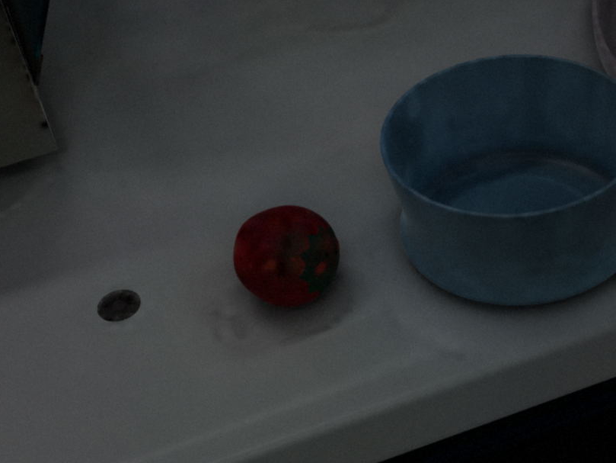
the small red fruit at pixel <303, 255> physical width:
47 mm
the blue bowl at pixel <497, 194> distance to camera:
695 mm
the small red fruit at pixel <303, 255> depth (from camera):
644 mm
